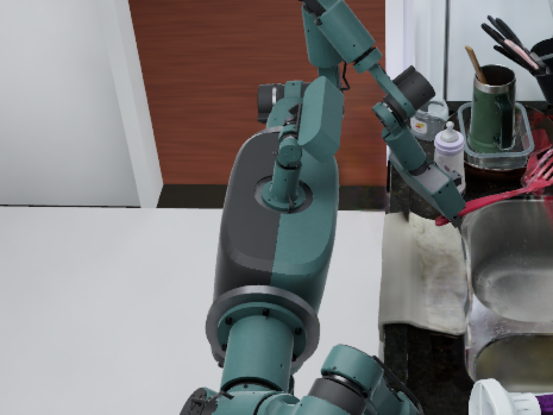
depth of the beige towel at (x=408, y=256) = 1.99 m
more distant: the point at (x=269, y=289) or the metal dish rack at (x=551, y=111) = The metal dish rack at (x=551, y=111)
the point at (x=306, y=214) range from camera = 1.56 m
the point at (x=371, y=406) depth = 1.10 m
the point at (x=313, y=178) z-depth = 1.62 m
the point at (x=500, y=237) range from camera = 2.21 m
line length the point at (x=313, y=178) to the metal dish rack at (x=551, y=111) = 0.89 m
depth order the point at (x=519, y=42) vs the point at (x=106, y=251) - farther = The point at (x=106, y=251)
